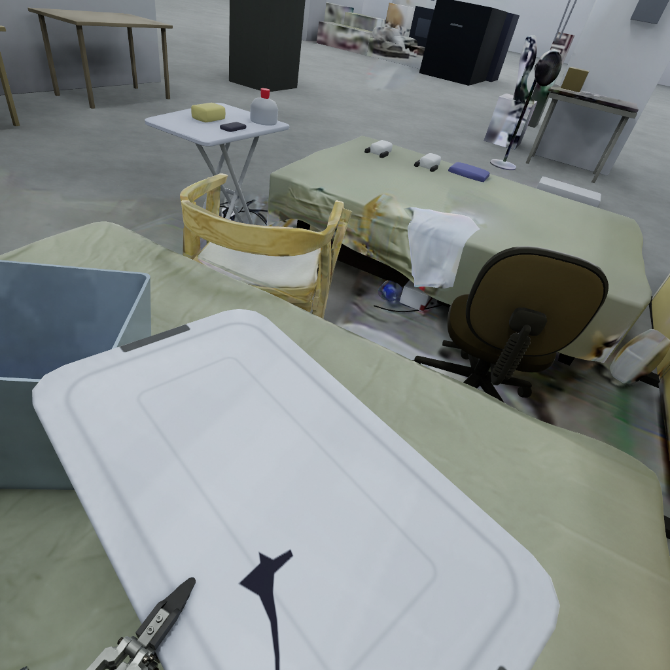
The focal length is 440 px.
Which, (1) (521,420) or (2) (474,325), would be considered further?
(2) (474,325)

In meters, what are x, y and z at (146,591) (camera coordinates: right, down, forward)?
(-0.171, 0.233, 0.399)

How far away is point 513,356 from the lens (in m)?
1.456

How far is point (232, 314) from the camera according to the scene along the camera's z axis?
0.736 meters

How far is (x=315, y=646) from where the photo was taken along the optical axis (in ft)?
1.267

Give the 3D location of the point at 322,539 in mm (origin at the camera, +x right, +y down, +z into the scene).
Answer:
(-13, 215, 462)

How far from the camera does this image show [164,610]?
0.380 meters

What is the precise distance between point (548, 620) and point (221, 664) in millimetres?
313

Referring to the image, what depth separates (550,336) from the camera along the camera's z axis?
1455 millimetres

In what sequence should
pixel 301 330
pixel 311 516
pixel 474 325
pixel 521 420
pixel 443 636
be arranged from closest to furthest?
pixel 443 636 → pixel 311 516 → pixel 521 420 → pixel 301 330 → pixel 474 325

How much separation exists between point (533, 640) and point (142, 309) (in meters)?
0.805

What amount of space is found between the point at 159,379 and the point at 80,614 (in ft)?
1.456

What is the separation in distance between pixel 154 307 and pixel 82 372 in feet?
2.632

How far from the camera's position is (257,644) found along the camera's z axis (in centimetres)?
38.1

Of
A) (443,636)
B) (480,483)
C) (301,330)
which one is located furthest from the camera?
(301,330)

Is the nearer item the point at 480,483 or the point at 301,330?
the point at 480,483

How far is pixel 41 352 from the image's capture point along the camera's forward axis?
39.18 inches

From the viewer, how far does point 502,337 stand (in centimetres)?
150.9

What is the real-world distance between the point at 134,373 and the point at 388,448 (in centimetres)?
35.9

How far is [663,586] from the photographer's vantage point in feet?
2.924

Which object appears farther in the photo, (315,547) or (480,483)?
(480,483)

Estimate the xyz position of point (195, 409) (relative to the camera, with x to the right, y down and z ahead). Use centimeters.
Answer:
(-18.0, 9.7, 56.8)

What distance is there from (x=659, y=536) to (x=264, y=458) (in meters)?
0.975
